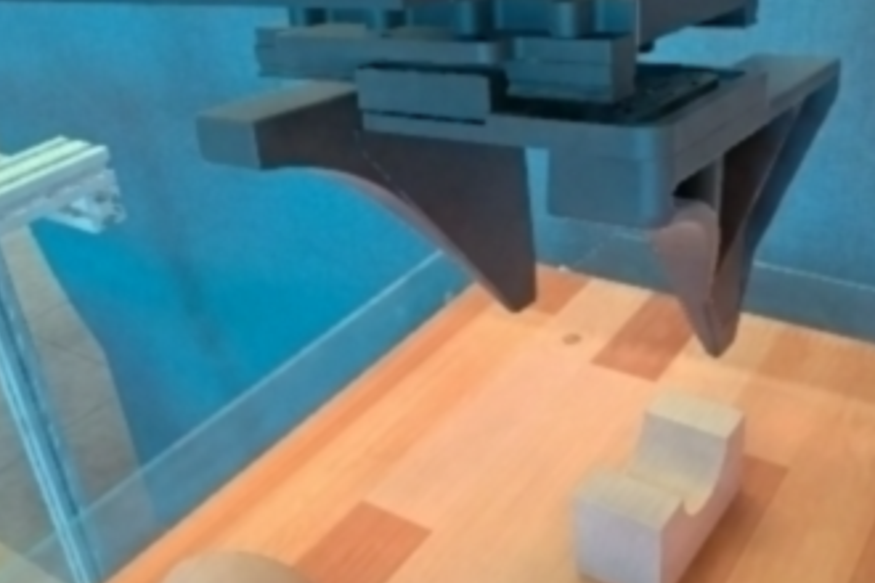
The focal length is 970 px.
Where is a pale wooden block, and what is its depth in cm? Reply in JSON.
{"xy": [632, 515], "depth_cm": 27.2}
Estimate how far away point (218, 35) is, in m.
0.642
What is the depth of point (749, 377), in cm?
37.5
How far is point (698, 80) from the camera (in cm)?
17.5
